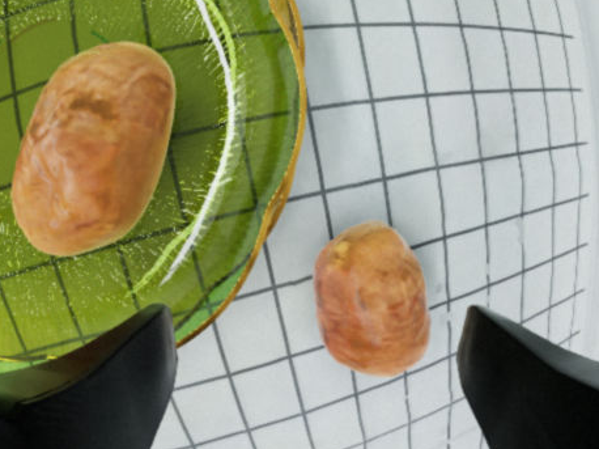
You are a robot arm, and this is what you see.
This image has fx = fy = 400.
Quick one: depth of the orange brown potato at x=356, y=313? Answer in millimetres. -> 189mm, roughly.
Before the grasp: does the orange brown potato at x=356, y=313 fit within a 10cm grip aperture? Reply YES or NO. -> YES
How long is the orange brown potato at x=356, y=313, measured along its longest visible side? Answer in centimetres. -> I'd say 8.3cm.
